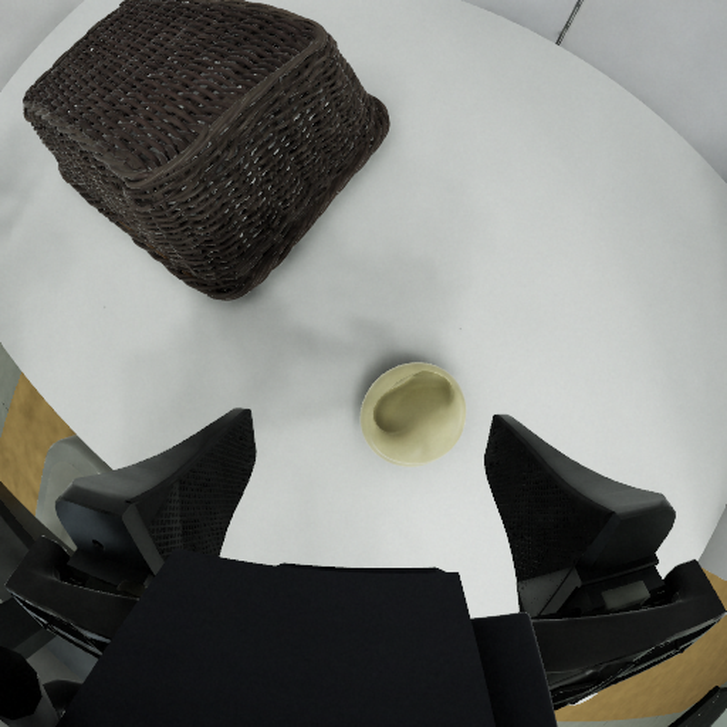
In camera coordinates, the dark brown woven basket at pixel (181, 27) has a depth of 5.6in.
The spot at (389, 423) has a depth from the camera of 7.8in.
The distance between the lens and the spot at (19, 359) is 9.1in.
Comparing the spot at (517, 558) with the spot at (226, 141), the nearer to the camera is the spot at (517, 558).
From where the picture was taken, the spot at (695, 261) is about 8.8in away.
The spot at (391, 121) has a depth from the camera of 9.1in.
